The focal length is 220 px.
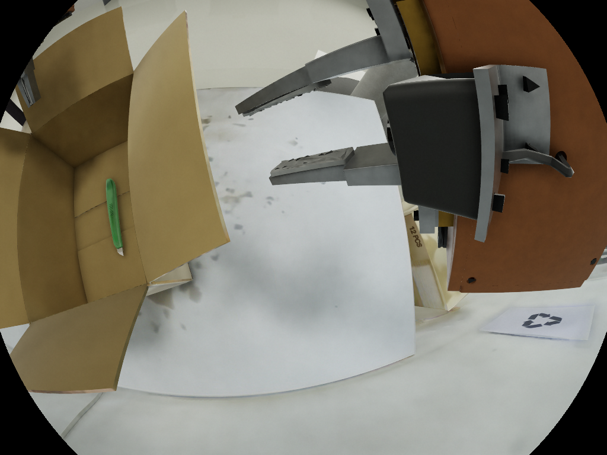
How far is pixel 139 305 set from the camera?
134mm

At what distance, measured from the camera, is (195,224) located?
0.410 feet

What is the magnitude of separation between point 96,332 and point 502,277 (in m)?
0.251

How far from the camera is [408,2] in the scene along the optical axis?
3.0cm

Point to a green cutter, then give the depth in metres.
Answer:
[112,189], 0.285 metres

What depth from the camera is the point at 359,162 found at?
8.0cm

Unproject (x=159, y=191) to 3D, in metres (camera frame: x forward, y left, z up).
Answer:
(0.143, 0.110, 0.027)

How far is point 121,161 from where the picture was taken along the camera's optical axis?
30.7cm

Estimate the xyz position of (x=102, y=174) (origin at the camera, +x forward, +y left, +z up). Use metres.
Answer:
(0.293, 0.389, 0.102)

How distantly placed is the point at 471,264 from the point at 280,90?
0.100m

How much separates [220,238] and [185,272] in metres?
0.213

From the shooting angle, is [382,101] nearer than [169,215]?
No

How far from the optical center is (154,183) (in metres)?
0.147

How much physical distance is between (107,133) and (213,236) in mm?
391

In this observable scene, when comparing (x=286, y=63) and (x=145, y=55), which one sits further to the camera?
(x=286, y=63)

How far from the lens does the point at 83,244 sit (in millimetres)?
264

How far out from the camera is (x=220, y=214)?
119 mm

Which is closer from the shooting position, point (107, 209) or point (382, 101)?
point (107, 209)
